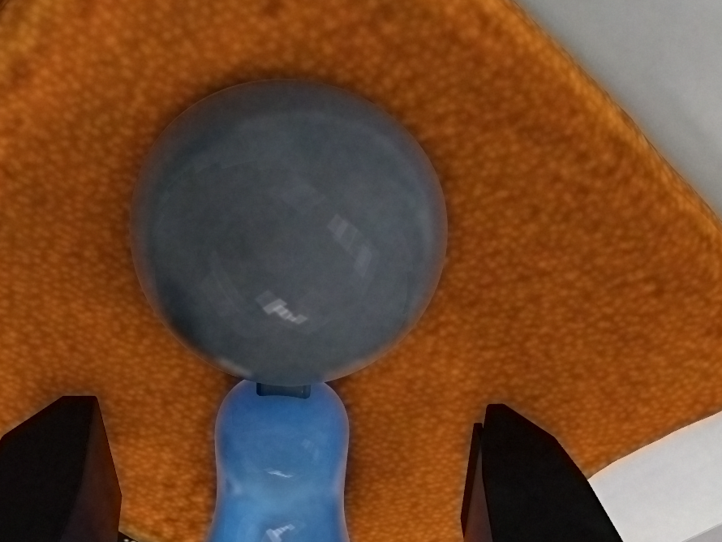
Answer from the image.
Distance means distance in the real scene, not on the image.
- Tell me the distance between pixel [556, 494] and pixel [155, 277].
- Around 52 millimetres.
- Which one is farther, camera-wise: pixel [155, 277] or pixel [684, 101]?
- Probably pixel [684, 101].
- Any idea how far pixel [684, 101] is from pixel [0, 77]?
- Just about 84 millimetres.
